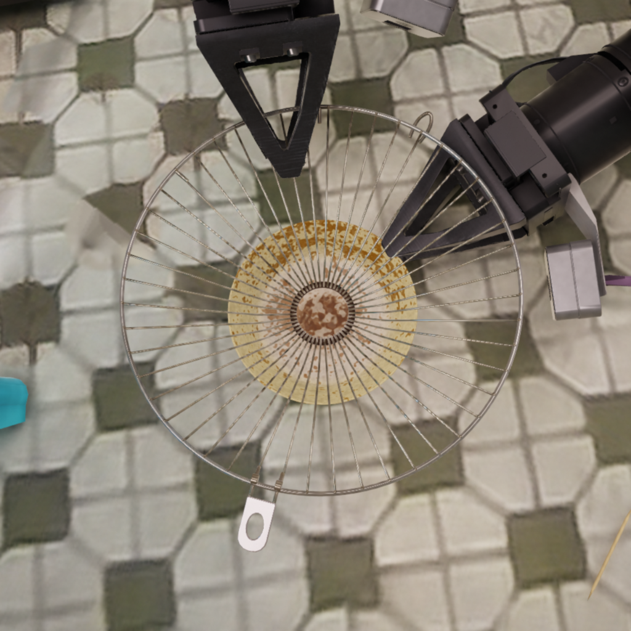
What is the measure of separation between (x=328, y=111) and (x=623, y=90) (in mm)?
155

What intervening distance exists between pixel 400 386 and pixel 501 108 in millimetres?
156

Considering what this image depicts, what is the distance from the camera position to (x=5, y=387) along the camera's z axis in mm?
368

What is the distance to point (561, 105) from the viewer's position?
319 mm

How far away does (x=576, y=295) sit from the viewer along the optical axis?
1.028 feet

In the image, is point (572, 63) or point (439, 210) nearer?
point (572, 63)

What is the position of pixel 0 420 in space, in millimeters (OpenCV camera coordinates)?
(-193, 65, 363)

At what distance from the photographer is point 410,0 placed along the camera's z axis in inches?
11.26

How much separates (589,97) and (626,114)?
0.069ft

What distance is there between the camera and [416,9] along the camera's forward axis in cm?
28.8

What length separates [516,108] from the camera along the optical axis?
0.304 metres

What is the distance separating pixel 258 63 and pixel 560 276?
0.193m

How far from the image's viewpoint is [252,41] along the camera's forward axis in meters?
0.277

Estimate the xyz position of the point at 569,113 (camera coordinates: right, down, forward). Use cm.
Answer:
(13.6, -10.8, 31.7)

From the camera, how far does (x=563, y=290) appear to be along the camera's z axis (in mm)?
315

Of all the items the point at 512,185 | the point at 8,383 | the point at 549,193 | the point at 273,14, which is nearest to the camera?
the point at 273,14

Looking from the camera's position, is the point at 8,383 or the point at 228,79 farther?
the point at 8,383

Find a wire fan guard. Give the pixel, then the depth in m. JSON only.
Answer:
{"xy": [260, 506], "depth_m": 0.284}
